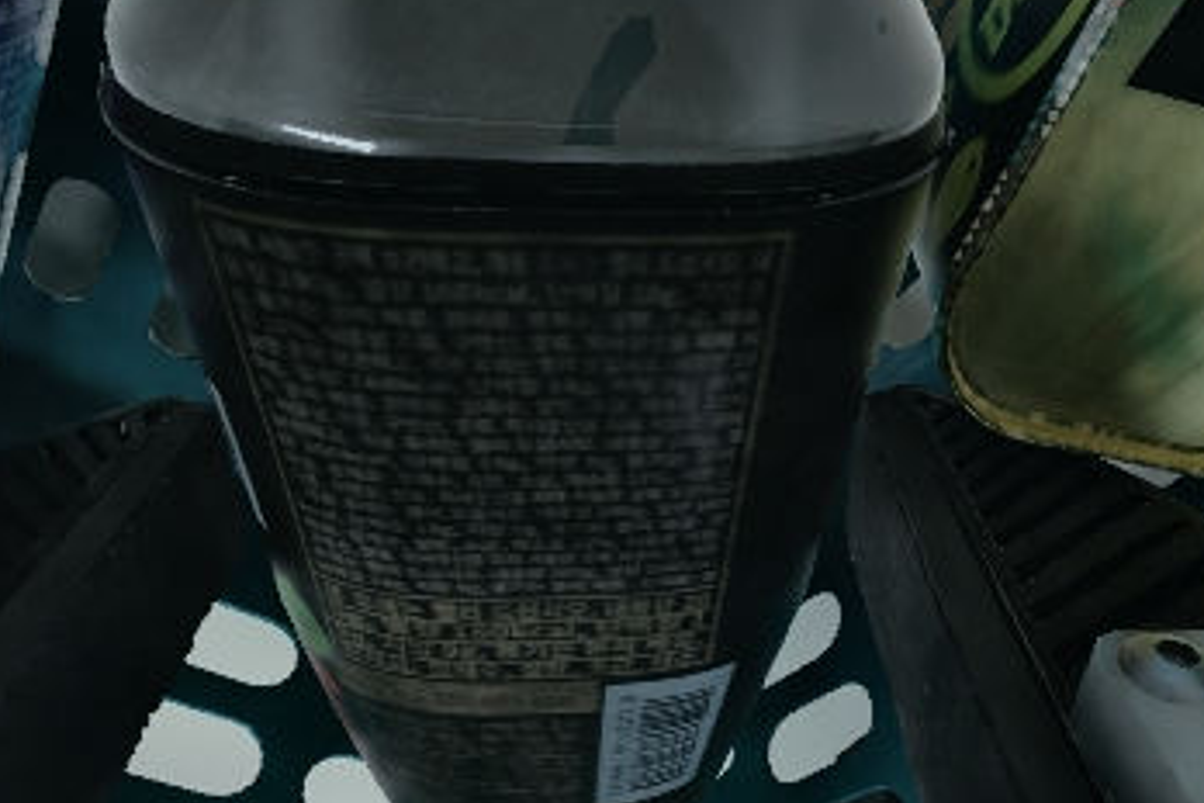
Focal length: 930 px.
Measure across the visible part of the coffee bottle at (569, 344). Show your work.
True size ≈ 5.5 cm
Opposite edges: (194, 344), (881, 344)
Size in pixels = 881 - 194 = 687 px
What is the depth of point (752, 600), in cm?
9.7
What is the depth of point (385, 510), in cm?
8.0
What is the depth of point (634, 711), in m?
0.106
